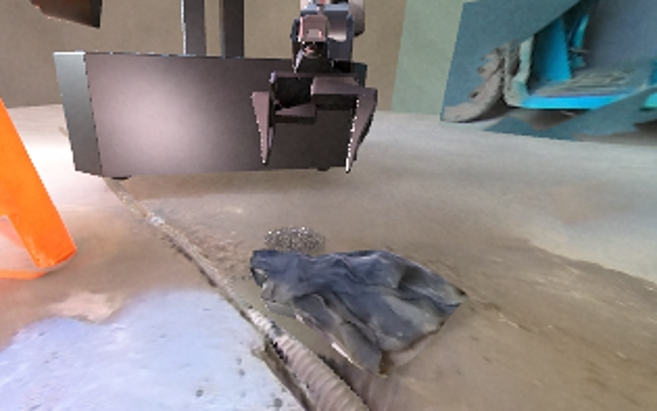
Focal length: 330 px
The nearer to the camera, of point (176, 122) and the dark grey rag at (399, 316), is the dark grey rag at (399, 316).
Of point (226, 69) and point (313, 311), nearest the camera position is point (313, 311).
Of the two, point (28, 180) and point (226, 13), the one nearest the camera is point (28, 180).
The camera sees point (220, 126) at a depth of 59.7cm.
The distance between the lens and point (234, 78) is 58.2cm.
